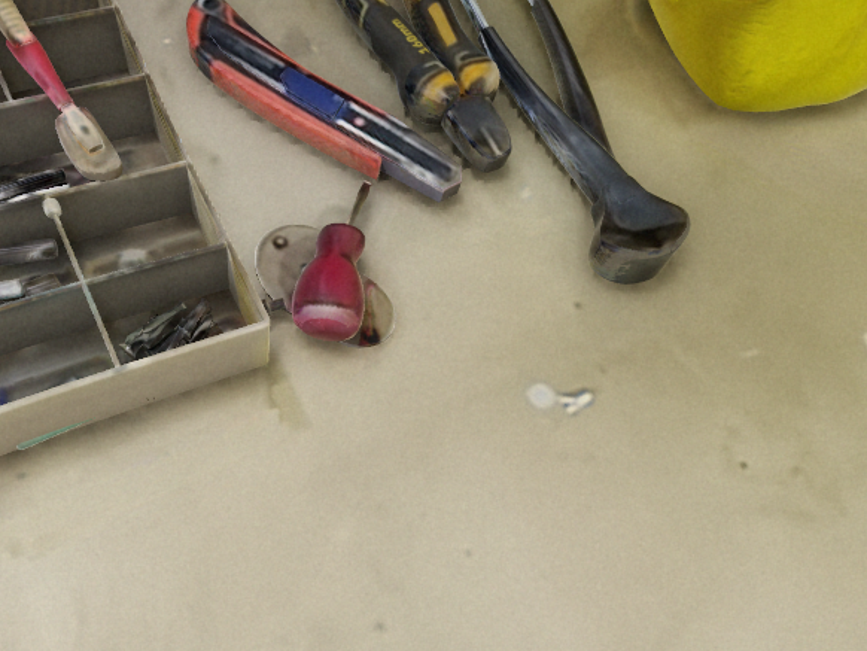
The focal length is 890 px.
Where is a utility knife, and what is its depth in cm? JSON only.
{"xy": [386, 142], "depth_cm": 41.1}
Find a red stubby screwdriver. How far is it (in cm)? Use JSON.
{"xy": [325, 303], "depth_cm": 36.5}
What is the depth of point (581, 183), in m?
0.42
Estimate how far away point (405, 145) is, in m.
0.41
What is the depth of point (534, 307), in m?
0.41
